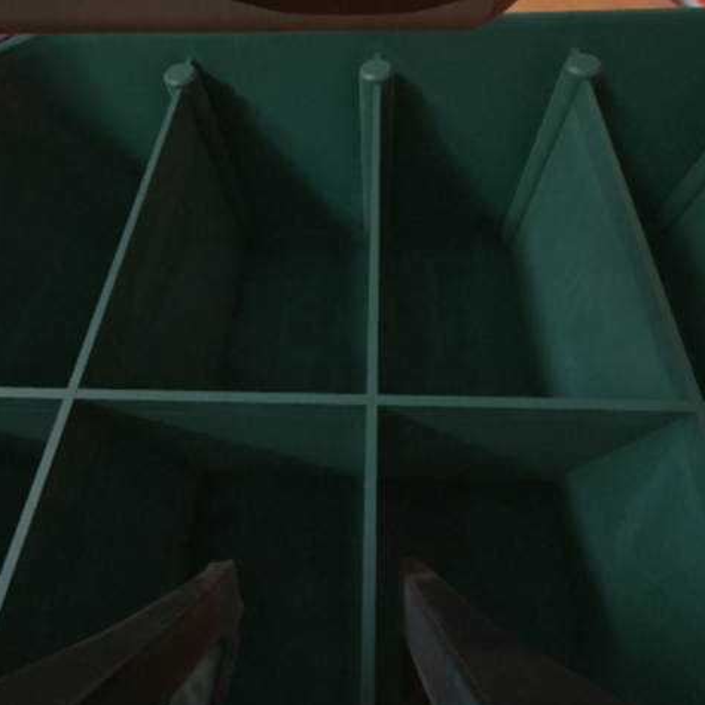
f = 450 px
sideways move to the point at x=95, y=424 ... 5 cm left
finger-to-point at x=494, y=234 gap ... 16 cm
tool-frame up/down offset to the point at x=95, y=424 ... 3 cm up
